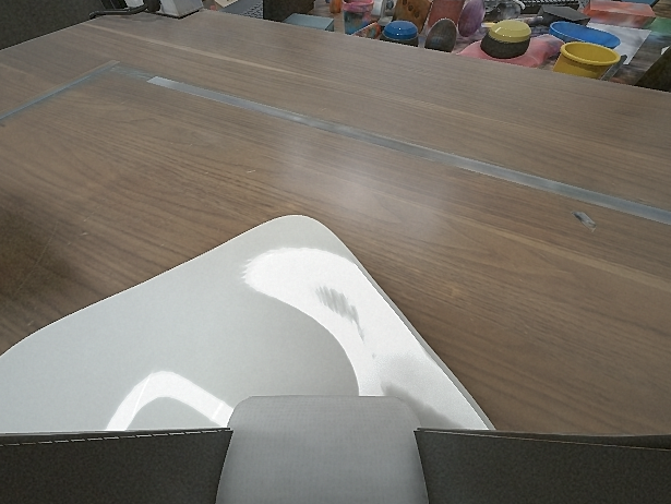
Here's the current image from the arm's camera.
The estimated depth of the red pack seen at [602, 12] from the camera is 61.2 centimetres.
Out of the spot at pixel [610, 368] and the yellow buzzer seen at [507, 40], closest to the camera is the spot at pixel [610, 368].
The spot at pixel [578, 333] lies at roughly 16.2 centimetres from the camera.
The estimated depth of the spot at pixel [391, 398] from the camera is 6.7 centimetres.
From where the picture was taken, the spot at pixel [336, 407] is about 6.2 centimetres away.
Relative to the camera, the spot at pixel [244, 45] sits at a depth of 41.0 centimetres.
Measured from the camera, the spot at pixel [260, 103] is 31.2 centimetres away.
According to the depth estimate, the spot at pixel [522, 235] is 20.5 centimetres from the camera.
